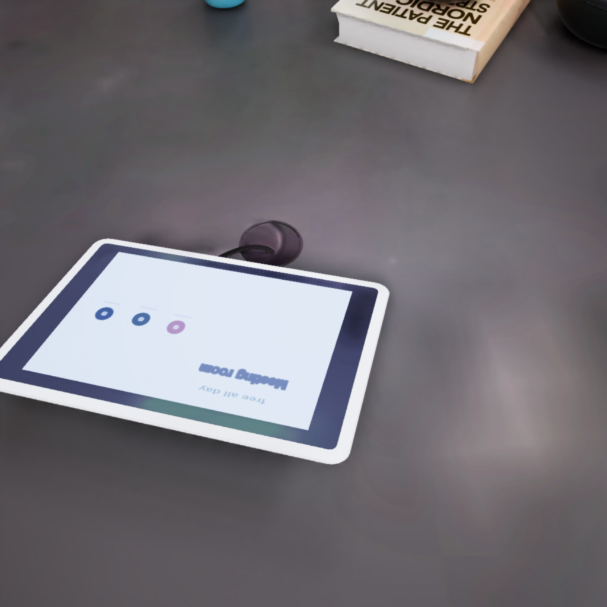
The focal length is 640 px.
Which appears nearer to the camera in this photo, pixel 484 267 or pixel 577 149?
pixel 484 267

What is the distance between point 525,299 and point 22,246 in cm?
45.8

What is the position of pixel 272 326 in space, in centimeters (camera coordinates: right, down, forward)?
(-2.4, 1.8, 49.5)

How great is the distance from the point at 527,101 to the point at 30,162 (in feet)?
1.78

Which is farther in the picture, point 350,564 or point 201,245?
point 201,245

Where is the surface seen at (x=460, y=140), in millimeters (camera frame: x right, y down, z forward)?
(166, -172, 680)

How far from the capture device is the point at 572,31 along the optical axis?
0.78 metres

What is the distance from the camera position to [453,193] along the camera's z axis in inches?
24.91

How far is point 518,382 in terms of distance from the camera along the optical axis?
1.658ft

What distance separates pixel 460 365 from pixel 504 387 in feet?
0.12

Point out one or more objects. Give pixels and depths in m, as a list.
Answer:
- white-framed tablet [118, 320]: 0.498 m

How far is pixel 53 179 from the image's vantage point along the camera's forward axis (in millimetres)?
654

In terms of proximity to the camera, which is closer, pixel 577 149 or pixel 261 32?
pixel 577 149

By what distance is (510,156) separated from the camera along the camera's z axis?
66.4cm

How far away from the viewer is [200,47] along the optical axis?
31.20 inches

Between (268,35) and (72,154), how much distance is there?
0.977 ft

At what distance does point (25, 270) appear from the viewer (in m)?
0.58

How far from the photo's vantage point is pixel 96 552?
1.421ft
